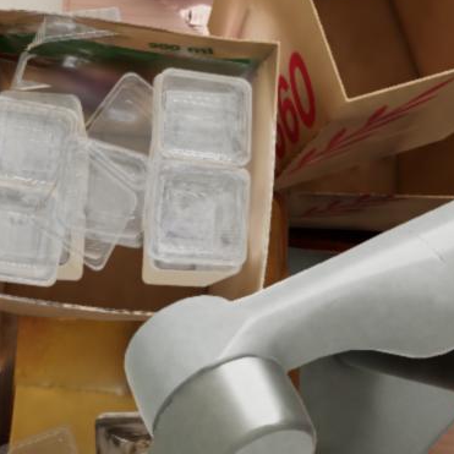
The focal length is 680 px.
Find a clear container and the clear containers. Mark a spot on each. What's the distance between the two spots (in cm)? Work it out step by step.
Clear container: at (87, 209), depth ≈ 65.3 cm
Clear containers: at (189, 196), depth ≈ 73.2 cm
Gap across the image ≈ 10.2 cm
Depth gap = 73.2 − 65.3 = 7.9 cm
Total distance = √(gap across the image² + depth gap²) = √(10.2² + 7.9²) = 12.9 cm
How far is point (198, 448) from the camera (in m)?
0.37
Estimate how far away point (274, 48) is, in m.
0.70
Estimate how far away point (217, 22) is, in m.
1.04
